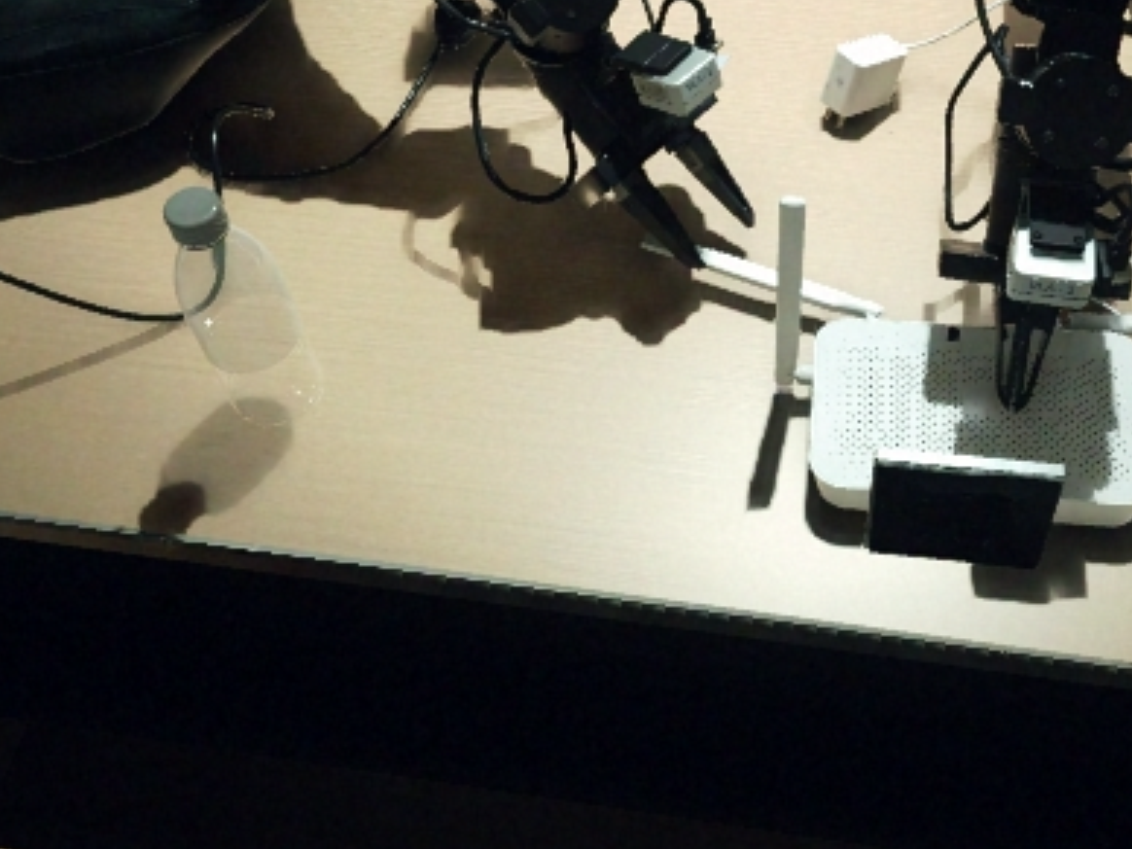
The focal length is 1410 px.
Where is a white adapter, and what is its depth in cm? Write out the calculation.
Position in the image: (853, 68)
Edge pixels: (850, 116), (877, 35)
Apparent span = √((877 - 850)² + (116 - 35)²) = 85 px
True span ≈ 6.3 cm
Depth = focal length × true span / apparent span = 1410 × 6.3 / 85 = 104.5 cm
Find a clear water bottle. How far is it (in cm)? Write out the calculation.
Position in the image: (258, 296)
Edge pixels: (201, 349), (294, 302)
Apparent span = √((294 - 201)² + (349 - 302)²) = 104 px
True span ≈ 5.6 cm
Depth = focal length × true span / apparent span = 1410 × 5.6 / 104 = 75.9 cm
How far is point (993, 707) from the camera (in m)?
0.847
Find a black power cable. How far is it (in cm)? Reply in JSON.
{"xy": [453, 30], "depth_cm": 105.5}
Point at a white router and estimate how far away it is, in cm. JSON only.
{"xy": [1095, 386], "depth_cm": 83.7}
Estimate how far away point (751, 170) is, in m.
0.993
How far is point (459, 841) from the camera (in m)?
1.448
